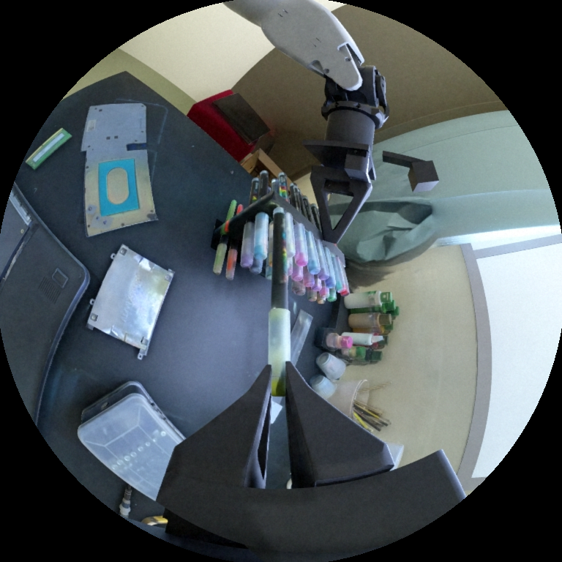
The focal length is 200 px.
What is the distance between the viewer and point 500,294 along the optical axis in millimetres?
248

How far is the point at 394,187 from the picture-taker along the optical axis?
0.652m

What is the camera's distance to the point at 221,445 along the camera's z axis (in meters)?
0.035

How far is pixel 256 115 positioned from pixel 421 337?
1263mm

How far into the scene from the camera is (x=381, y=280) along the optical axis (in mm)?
531

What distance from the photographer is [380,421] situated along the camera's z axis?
30.7 cm

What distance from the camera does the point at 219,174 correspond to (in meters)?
0.274

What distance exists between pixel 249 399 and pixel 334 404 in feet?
1.198

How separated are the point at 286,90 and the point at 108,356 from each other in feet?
4.972

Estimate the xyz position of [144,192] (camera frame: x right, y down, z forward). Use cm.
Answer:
(-17.0, -11.1, 18.6)

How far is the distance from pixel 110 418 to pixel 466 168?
107.1 cm

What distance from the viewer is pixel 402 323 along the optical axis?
0.420 m

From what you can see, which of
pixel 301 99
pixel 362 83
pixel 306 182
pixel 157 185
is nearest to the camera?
pixel 362 83

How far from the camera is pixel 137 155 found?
0.572 ft

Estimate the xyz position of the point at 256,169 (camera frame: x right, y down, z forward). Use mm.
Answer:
(-113, -517, 804)

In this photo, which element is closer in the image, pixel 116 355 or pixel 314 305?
pixel 116 355
